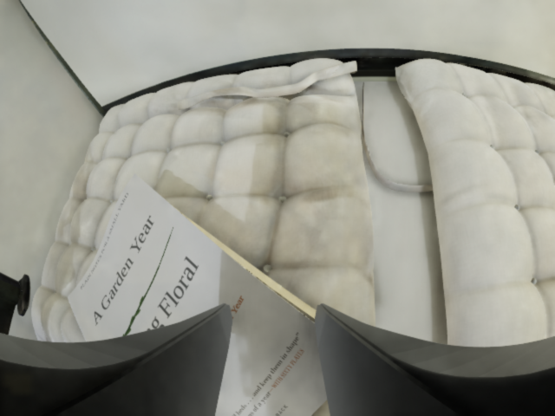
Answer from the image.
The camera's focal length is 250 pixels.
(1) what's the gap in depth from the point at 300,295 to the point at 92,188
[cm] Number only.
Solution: 10.9
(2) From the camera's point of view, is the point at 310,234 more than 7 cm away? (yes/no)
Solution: yes
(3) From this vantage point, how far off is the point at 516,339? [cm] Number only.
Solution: 9.1
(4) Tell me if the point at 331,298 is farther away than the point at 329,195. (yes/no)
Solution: no
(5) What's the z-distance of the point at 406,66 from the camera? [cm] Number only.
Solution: 24.3
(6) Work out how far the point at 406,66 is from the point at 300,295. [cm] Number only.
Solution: 28.6
